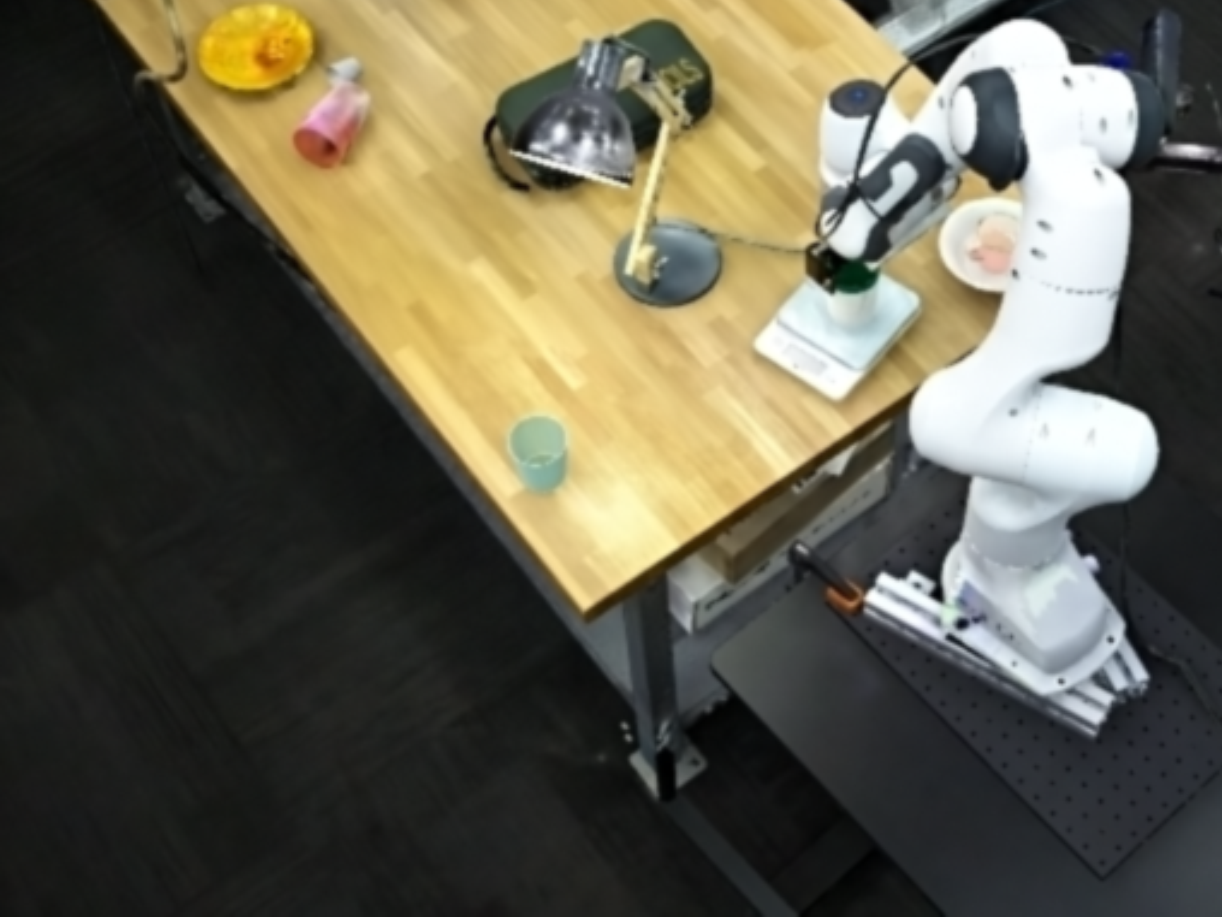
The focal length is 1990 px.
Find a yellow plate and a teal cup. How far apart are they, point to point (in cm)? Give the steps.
Yellow plate: pixel (232, 61), depth ≈ 298.0 cm
Teal cup: pixel (547, 460), depth ≈ 259.3 cm
Gap in the image plane ≈ 77.0 cm
Depth gap = 298.0 - 259.3 = 38.7 cm
Distance = √(gap in the image plane² + depth gap²) = √(77.0² + 38.7²) = 86.2 cm
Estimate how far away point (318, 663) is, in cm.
322.1
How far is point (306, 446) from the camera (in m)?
3.450
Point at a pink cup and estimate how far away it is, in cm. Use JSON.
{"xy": [309, 143], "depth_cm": 287.6}
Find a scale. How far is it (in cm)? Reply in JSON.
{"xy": [811, 350], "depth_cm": 267.0}
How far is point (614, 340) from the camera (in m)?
2.703
